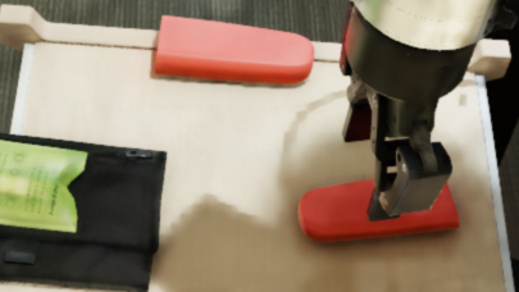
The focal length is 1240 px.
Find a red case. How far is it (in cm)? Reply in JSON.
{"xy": [255, 54], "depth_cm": 91.5}
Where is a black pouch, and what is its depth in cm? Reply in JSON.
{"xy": [92, 254], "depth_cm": 79.8}
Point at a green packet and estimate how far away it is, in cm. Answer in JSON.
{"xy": [42, 181], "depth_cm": 80.8}
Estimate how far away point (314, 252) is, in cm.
83.6
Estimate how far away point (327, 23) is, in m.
1.930
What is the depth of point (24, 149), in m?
0.821
